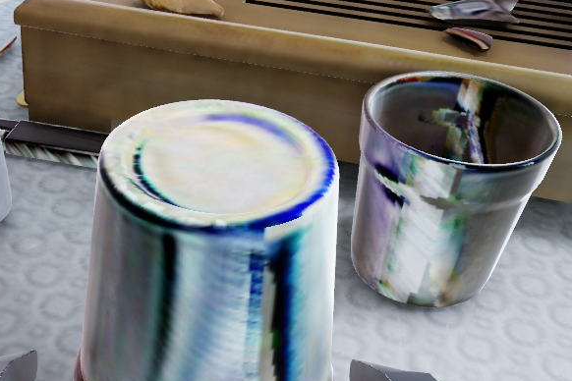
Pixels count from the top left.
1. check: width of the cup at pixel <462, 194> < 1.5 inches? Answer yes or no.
No
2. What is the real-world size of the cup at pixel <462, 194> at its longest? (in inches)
I'd say 3.7 inches.
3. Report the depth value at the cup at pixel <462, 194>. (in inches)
The depth is 10.8 inches.
